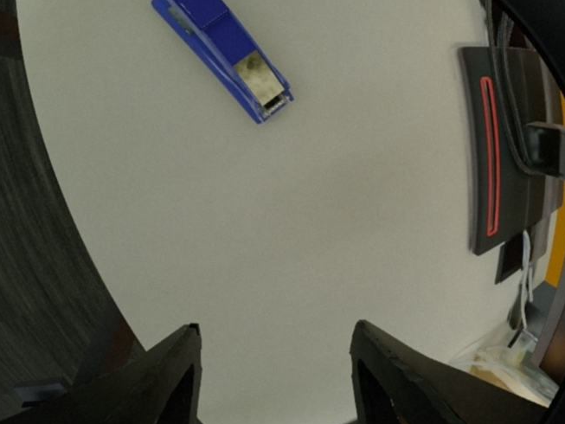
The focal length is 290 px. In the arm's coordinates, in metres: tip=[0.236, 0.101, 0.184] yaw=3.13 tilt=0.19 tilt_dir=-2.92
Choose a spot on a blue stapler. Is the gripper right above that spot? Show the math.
Blue stapler: at (210, 16)
Spot straight below the gripper: (239, 214)
Error right in the picture ≈ -0.018 m
Error up in the picture ≈ 0.133 m
Picture right, in the arm's axes = (cos(yaw), sin(yaw)) = (cos(3.13), sin(3.13)) = (-1.000, 0.012)
Picture up, in the arm's axes = (-sin(yaw), cos(yaw)) = (-0.012, -1.000)
Move = error right × picture right + error up × picture up = -0.018 × (-1.000, 0.012) + 0.133 × (-0.012, -1.000) = (0.016, -0.133) m
Target = tip + move = (0.236, 0.101) + (0.016, -0.133) = (0.252, -0.032) m
Length of the move = √(0.016² + (-0.133)²) = 0.134 m
Lined up (within 0.02 m)? 0.134 ≥ 0.02, so no
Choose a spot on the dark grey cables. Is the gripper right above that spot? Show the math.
Dark grey cables: at (507, 33)
Spot straight below the gripper: (239, 214)
Error right in the picture ≈ 0.291 m
Error up in the picture ≈ 0.197 m
Picture right, in the arm's axes = (cos(yaw), sin(yaw)) = (cos(3.13), sin(3.13)) = (-1.000, 0.012)
Picture up, in the arm's axes = (-sin(yaw), cos(yaw)) = (-0.012, -1.000)
Move = error right × picture right + error up × picture up = 0.291 × (-1.000, 0.012) + 0.197 × (-0.012, -1.000) = (-0.293, -0.194) m
Target = tip + move = (0.236, 0.101) + (-0.293, -0.194) = (-0.057, -0.093) m
Length of the move = √((-0.293)² + (-0.194)²) = 0.351 m
Lined up (within 0.02 m)? 0.351 ≥ 0.02, so no
